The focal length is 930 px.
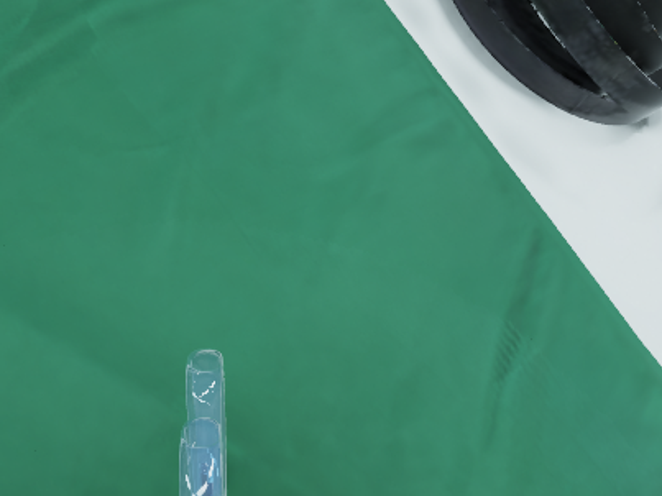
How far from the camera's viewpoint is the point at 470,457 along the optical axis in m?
0.455

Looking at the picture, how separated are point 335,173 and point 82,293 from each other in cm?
17.1

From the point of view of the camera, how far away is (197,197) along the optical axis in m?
0.448

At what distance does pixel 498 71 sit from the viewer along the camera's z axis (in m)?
0.689

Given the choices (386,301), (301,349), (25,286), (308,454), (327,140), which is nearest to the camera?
(25,286)

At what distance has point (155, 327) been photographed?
0.402 metres

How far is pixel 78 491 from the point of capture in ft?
1.127

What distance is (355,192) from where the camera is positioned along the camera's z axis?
1.665 feet

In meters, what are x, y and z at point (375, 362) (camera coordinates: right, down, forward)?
(0.022, 0.056, 0.456)

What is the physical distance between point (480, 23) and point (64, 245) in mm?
400

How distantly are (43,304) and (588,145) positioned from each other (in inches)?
18.03

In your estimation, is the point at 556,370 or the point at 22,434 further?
the point at 556,370

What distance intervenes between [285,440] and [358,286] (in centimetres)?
10.5

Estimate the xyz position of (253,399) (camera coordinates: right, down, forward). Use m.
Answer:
(-0.034, 0.067, 0.408)

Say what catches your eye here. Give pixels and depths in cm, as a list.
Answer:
- scissors (197,478): 19.5 cm

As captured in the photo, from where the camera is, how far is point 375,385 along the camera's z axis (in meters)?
0.448

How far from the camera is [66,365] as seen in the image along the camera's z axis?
0.362 m

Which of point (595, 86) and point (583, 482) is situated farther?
point (595, 86)
